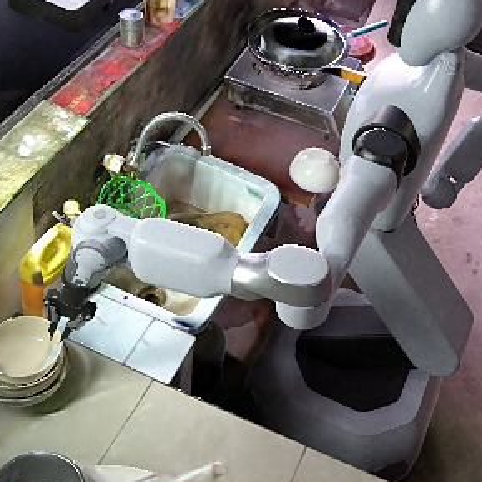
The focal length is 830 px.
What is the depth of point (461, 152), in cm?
218.5
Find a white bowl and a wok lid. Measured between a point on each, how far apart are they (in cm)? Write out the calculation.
White bowl: at (321, 178), depth ≈ 223.3 cm
Wok lid: at (288, 45), depth ≈ 235.9 cm
Gap in the image plane ≈ 38.4 cm
Depth gap = 235.9 - 223.3 = 12.6 cm
Total distance = √(gap in the image plane² + depth gap²) = √(38.4² + 12.6²) = 40.4 cm
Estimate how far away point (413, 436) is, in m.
2.228
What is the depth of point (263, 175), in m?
2.257
